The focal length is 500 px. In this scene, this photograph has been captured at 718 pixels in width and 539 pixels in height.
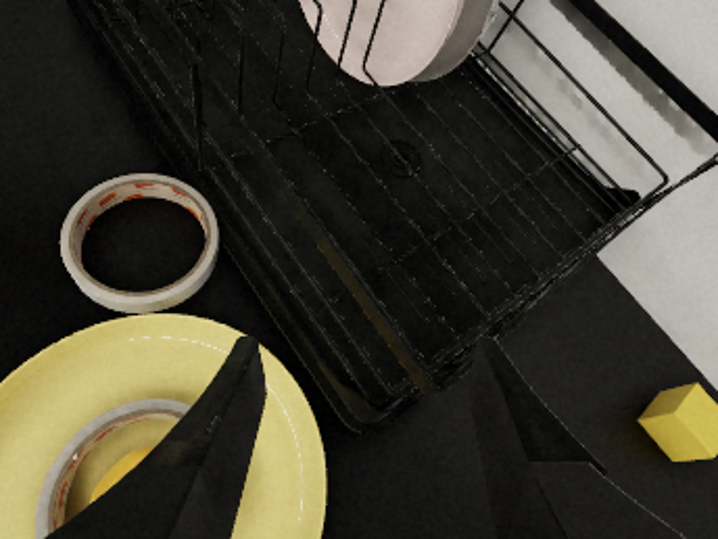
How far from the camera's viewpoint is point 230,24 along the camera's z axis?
40.4 cm

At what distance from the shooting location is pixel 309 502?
286mm

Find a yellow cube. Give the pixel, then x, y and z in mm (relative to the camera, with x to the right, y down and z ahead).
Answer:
[677,427], at (212, 102, 339)

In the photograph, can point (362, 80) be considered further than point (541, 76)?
No

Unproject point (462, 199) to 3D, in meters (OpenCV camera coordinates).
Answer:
(0.082, -0.058, 0.391)

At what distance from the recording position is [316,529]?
0.273 m

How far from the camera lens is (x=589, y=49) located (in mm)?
401

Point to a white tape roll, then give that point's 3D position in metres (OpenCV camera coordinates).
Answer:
(55, 502), at (-0.143, 0.108, 0.247)

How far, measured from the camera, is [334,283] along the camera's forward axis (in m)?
0.335

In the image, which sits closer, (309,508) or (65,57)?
(309,508)

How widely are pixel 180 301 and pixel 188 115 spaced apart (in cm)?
14.0

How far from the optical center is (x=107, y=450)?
27.6 centimetres

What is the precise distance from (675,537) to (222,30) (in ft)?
1.416

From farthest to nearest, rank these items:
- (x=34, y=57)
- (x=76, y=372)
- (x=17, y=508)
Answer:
(x=34, y=57), (x=76, y=372), (x=17, y=508)

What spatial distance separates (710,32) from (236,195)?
1.149 ft

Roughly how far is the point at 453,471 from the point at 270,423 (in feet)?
0.386

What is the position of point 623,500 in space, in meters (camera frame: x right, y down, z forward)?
(0.046, 0.039, 0.090)

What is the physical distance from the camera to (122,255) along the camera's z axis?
32.1 cm

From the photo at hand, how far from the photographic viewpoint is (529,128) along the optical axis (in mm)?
441
